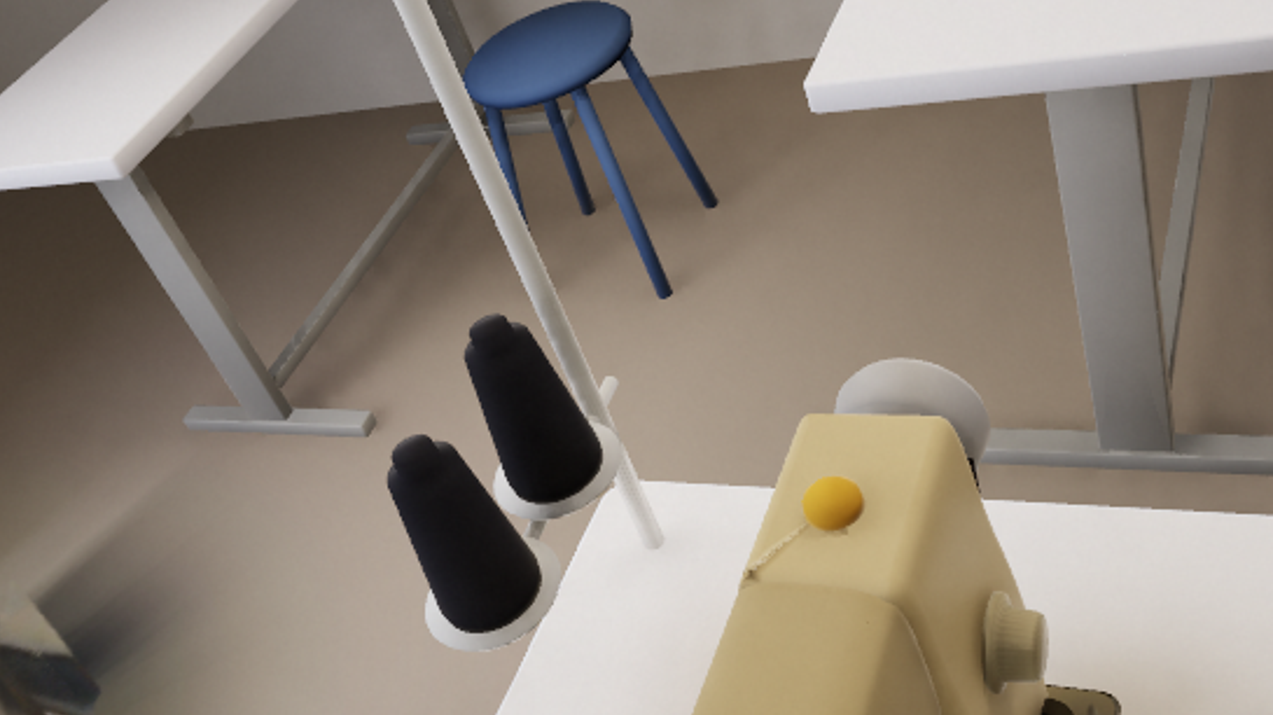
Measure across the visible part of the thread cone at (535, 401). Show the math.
True size ≈ 5.4 cm
Edge pixels: (488, 432), (564, 383)
Size in the image = √((564 - 488)² + (432 - 383)²) = 90 px
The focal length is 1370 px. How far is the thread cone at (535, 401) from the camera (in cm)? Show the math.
Distance = focal length · true size / size in the image = 1370 · 5.4 / 90 = 82.2 cm
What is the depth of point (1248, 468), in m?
1.713
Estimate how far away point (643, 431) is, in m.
2.201
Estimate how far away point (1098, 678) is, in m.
0.777
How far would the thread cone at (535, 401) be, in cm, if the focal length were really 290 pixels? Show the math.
Distance = focal length · true size / size in the image = 290 · 5.4 / 90 = 17.4 cm
